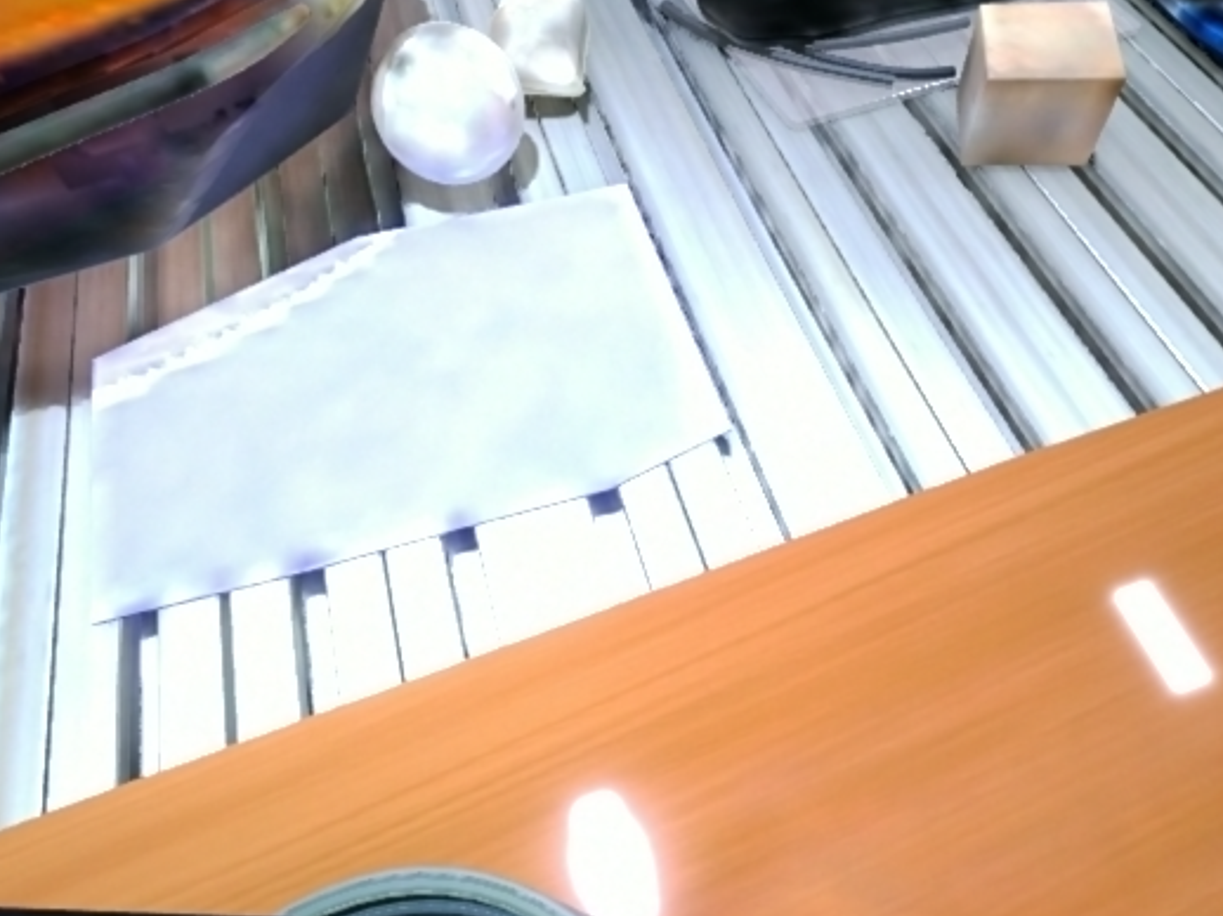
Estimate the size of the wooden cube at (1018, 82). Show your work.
Physical span ≈ 6.4 cm
Endpoints: (958, 82), (1126, 82)
Apparent span = 1126 - 958 = 168 px
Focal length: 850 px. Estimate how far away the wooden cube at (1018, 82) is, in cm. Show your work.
Depth = focal length * physical span / apparent span = 850 * 6.4 / 168 = 32.4 cm
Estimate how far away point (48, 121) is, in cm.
21.8
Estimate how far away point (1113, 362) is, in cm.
29.4
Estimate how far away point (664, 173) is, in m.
0.338
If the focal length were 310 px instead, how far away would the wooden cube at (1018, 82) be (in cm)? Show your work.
Depth = focal length * physical span / apparent span = 310 * 6.4 / 168 = 11.8 cm
